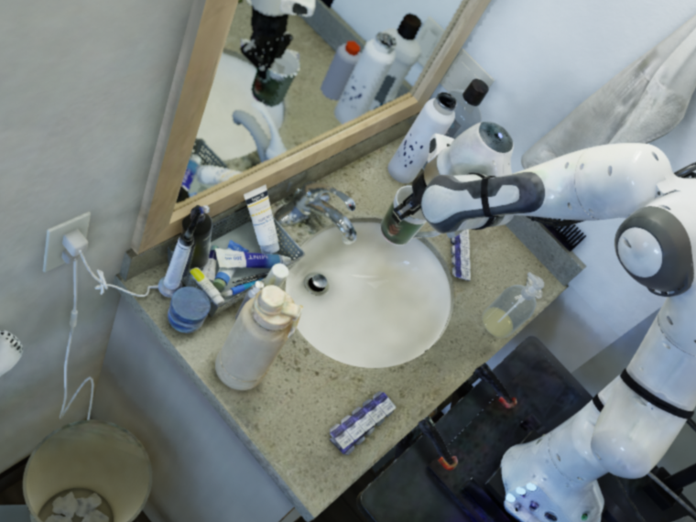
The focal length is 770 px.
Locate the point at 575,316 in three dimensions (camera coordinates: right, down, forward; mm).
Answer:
(565, 138, 1887)

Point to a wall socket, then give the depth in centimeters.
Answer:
[56, 236], 116.1 centimeters

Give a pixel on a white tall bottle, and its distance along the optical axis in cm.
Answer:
(410,165), 177.8 cm

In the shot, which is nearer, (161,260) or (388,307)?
(161,260)

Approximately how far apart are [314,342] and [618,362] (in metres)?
0.809

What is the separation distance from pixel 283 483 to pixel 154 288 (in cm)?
43.0

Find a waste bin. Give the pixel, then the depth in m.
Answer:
(68, 501), 1.918 m

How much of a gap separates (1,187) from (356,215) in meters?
0.869

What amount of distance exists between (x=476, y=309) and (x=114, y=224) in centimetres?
81.3

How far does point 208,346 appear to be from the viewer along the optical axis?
1416 millimetres

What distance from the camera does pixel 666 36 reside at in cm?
144.2

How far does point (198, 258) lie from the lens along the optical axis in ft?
4.777

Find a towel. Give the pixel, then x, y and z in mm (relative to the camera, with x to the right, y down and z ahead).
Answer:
[665, 88], at (584, -318, 1397)

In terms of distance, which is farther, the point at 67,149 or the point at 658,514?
the point at 658,514

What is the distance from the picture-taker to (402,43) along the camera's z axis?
1512 millimetres

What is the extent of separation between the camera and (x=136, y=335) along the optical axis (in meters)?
1.556

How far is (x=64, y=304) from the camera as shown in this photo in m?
1.379

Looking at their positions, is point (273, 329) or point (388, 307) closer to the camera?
point (273, 329)

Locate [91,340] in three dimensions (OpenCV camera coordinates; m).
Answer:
(-0.527, 0.163, 1.600)

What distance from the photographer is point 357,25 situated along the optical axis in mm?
1315

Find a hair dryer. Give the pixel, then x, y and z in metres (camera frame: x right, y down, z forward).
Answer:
(1, 349), at (-0.547, 0.140, 1.235)

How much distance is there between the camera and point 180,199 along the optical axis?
1358mm

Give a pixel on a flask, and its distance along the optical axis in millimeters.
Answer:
(247, 368), 1318 millimeters
